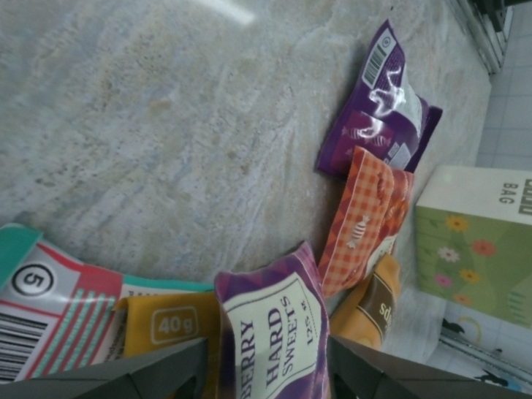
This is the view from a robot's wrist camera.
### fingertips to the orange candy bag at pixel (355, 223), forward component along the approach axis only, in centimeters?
Still 13.8 cm.

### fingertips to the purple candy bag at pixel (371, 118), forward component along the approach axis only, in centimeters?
Still 14.1 cm.

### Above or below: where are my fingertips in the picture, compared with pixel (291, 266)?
The fingertips appear below pixel (291, 266) in the picture.

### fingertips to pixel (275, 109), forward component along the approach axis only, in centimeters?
Still 8.1 cm.

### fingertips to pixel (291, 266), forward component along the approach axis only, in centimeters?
Still 6.0 cm.

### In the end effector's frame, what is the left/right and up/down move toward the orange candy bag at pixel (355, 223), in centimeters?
Shift 6.9 cm right and 3.7 cm up.

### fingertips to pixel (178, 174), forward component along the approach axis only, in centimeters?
Still 4.1 cm.

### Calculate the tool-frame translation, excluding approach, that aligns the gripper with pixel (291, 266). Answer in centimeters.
Move the gripper 1.1 cm right and 1.9 cm up.

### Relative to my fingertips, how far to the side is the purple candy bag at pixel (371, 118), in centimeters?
8.4 cm right, approximately.

